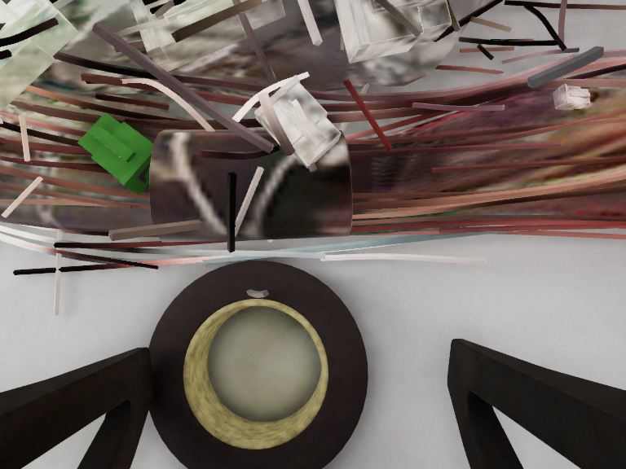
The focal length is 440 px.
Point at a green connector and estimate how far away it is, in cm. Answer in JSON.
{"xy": [121, 142], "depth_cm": 12.5}
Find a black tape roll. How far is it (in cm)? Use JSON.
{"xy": [179, 345], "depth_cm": 12.1}
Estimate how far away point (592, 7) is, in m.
0.154
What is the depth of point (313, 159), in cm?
10.3
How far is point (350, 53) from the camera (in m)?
0.107
